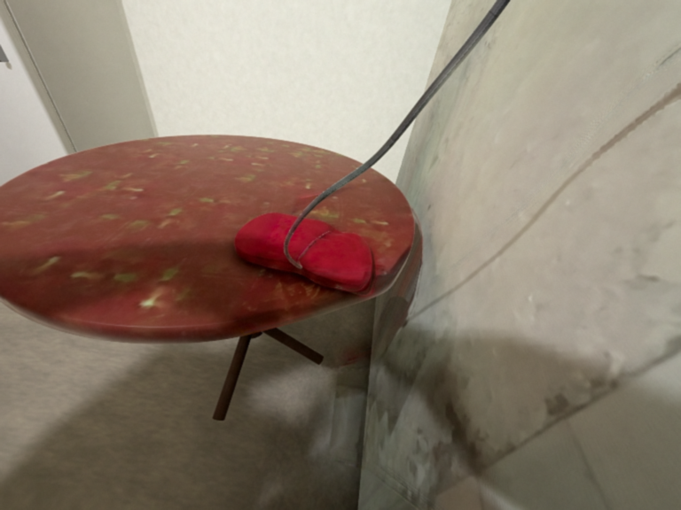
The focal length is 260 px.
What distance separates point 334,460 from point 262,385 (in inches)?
14.90

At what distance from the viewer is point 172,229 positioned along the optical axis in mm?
516

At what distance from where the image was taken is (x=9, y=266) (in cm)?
39.4

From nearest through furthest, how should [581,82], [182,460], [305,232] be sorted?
[581,82] < [305,232] < [182,460]

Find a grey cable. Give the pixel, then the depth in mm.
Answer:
(428, 96), 146 mm

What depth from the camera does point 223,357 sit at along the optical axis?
1.115 meters

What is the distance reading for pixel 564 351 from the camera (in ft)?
0.746

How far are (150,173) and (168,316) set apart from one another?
518mm

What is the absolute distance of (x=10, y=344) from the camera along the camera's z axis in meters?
1.040

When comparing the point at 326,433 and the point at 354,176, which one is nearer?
the point at 354,176

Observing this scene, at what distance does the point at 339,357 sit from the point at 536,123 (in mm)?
1088

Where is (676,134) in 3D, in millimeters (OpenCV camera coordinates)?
(233, -84, 181)

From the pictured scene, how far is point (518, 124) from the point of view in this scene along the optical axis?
0.394 metres

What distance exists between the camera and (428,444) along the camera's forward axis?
43.1 cm

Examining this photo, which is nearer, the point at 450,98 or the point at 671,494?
the point at 671,494

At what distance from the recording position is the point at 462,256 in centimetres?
47.9

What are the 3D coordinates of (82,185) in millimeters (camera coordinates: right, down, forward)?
(-596, -160, 601)

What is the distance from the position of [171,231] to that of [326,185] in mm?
430
